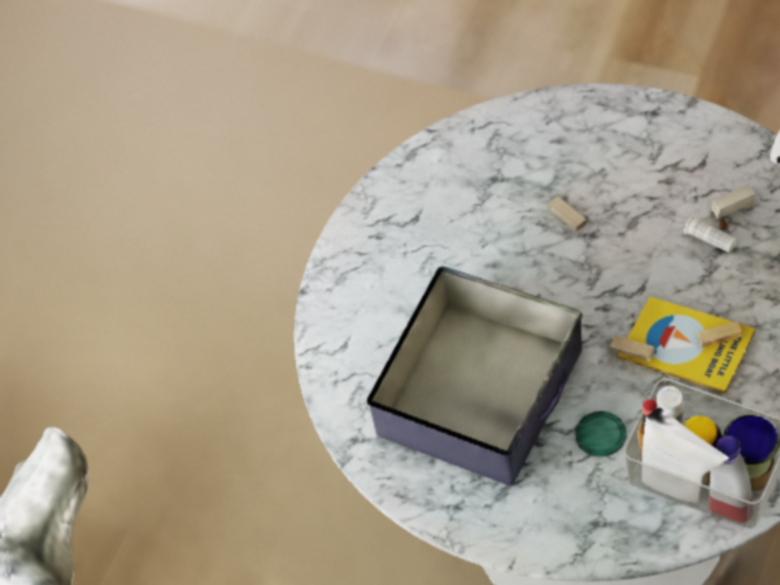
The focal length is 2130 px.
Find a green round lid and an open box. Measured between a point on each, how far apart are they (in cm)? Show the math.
Green round lid: at (594, 440), depth ~ 362.6 cm
Open box: at (507, 382), depth ~ 369.8 cm
Offset across the image ~ 17.8 cm
Depth offset = 369.8 - 362.6 = 7.2 cm
Straight-line distance = sqrt(offset across the image**2 + depth offset**2) = sqrt(17.8**2 + 7.2**2) = 19.2 cm
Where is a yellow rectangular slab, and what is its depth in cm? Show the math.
Location: (699, 365)
Edges: (634, 325), (740, 360)
Size in the image = sqrt((740 - 634)**2 + (360 - 325)**2) = 112 px
True size ~ 19.7 cm
Distance = focal length * true size / size in the image = 2130 * 19.7 / 112 = 374.7 cm
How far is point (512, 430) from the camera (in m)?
3.647
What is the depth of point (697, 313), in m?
3.747
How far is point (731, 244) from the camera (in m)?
3.799
